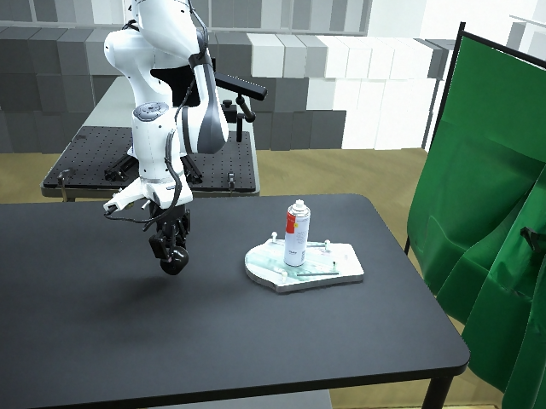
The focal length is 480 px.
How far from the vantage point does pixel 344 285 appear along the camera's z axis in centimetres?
111.6

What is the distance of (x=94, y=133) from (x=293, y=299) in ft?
3.564

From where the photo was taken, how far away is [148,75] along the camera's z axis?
1.374 m

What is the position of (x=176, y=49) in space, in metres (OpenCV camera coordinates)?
(-0.200, -0.320, 0.985)

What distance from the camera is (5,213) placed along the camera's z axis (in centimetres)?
129.3

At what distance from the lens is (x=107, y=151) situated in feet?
5.332

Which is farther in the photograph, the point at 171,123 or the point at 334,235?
the point at 334,235

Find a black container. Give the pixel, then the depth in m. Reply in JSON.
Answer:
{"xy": [178, 257], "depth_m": 1.043}

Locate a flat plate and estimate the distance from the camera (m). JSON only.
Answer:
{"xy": [321, 265], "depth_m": 1.145}

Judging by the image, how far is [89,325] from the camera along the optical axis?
3.158ft

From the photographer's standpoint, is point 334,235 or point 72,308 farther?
point 334,235

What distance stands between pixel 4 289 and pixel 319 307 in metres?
0.687

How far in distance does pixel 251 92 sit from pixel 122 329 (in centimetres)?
74.0

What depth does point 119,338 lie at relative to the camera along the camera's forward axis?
936 mm

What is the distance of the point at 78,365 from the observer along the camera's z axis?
876 millimetres

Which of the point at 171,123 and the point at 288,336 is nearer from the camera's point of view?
the point at 171,123

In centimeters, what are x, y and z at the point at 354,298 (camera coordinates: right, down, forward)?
(18.4, 21.3, 108.0)

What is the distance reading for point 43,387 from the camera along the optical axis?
83.1cm

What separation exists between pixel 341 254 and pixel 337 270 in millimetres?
68
